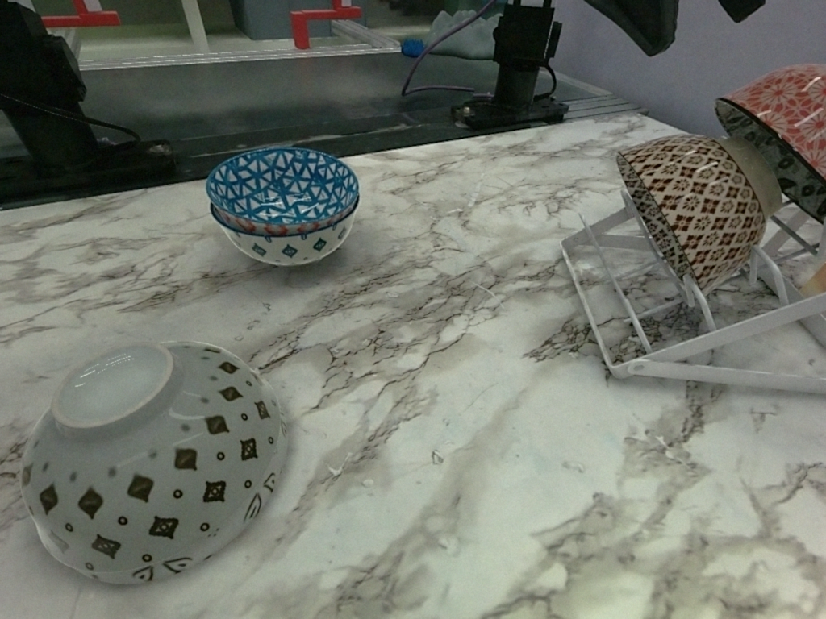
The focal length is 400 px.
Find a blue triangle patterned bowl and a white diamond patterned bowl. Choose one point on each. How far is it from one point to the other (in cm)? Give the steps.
Blue triangle patterned bowl: pixel (278, 180), depth ~ 37.0 cm
White diamond patterned bowl: pixel (153, 418), depth ~ 17.3 cm
Difference in the image plane ~ 16.6 cm
Depth difference = 37.0 - 17.3 = 19.7 cm
Distance = sqrt(difference in the image plane**2 + depth difference**2) = sqrt(16.6**2 + 19.7**2) = 25.8 cm
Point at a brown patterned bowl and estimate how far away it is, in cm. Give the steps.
Location: (711, 233)
Edges: (671, 135), (747, 261)
Apparent size = sqrt((747 - 671)**2 + (261 - 135)**2) = 147 px
Physical size ~ 9.0 cm
Distance = focal length * physical size / apparent size = 400 * 9.0 / 147 = 24.5 cm
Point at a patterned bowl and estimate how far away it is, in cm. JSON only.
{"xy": [281, 249], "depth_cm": 30.3}
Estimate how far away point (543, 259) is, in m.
0.383
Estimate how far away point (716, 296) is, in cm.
35.3
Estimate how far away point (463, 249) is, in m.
0.390
